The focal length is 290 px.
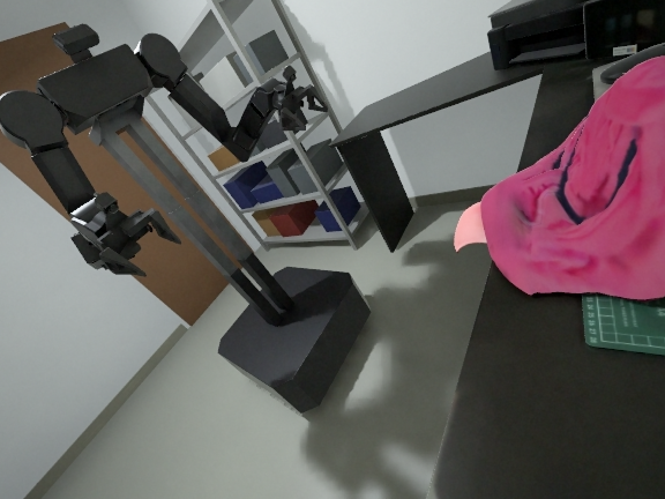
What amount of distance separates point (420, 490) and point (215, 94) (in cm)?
206.5

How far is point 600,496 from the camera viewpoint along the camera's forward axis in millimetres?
232

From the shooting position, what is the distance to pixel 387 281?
5.246 feet

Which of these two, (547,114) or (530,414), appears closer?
(530,414)

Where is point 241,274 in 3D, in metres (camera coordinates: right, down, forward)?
(-0.394, 0.106, 1.190)

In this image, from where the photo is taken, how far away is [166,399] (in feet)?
5.60

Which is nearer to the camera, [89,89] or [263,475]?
[89,89]

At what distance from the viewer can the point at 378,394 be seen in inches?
45.22

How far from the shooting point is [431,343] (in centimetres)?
121.2

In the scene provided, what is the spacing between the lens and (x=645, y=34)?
63.4 cm

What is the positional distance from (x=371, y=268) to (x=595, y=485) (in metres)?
1.51

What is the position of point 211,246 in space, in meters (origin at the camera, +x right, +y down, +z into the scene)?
(-0.483, -0.011, 1.093)

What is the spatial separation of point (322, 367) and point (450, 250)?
0.89 meters

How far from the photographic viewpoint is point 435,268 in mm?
1509

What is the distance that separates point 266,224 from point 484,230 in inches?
84.67

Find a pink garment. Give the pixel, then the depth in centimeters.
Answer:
[634, 192], 33.8 centimeters

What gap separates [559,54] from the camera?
80.0 cm

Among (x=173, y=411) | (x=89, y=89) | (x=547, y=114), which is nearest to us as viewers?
(x=547, y=114)
